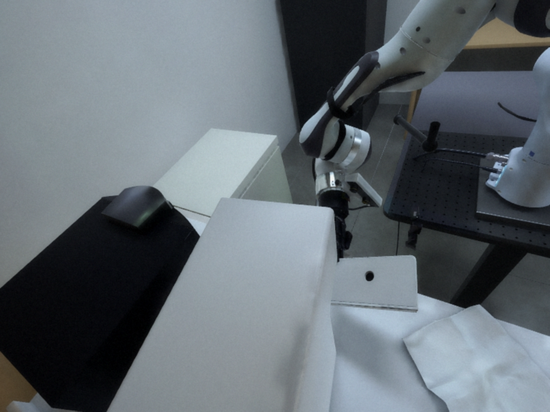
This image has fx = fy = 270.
Q: closest to cam between the grey rectangular slab located at (x=371, y=277) and pixel (x=306, y=217)?
(A) the grey rectangular slab located at (x=371, y=277)
(B) pixel (x=306, y=217)
A: B
Q: Is pixel (x=481, y=270) in front of pixel (x=23, y=295), as seen from the camera?
(A) Yes
(B) No
A: B
Q: Which sits further from the lens, pixel (x=430, y=106) or pixel (x=181, y=257)?
(A) pixel (x=430, y=106)
(B) pixel (x=181, y=257)
A: A
Q: Is the distance from the camera to pixel (x=457, y=148) smaller than the distance from the camera to pixel (x=165, y=1)?
(A) Yes
(B) No
A: A
Q: Straight-line distance, pixel (x=430, y=106) to the grey rectangular slab located at (x=371, y=277)?
(A) 2195 millimeters
(B) 4420 millimeters
(C) 541 millimeters
(D) 1089 millimeters
A: D
Q: Compute the norm of the vector from pixel (x=23, y=295) to pixel (x=165, y=1).
(A) 786 millimeters
(B) 1328 millimeters
A: B
